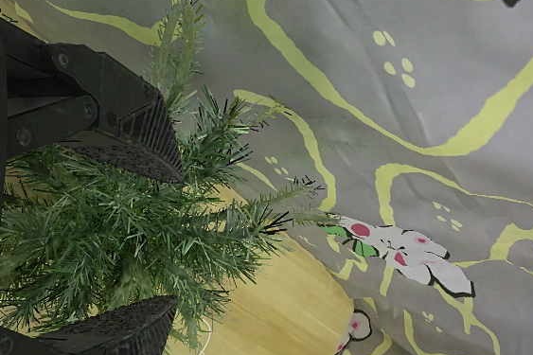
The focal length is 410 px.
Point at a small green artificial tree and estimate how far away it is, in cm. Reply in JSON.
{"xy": [112, 197], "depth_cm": 23.6}
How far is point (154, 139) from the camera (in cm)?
15.6
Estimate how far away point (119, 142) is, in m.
0.14
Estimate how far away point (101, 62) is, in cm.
12.3
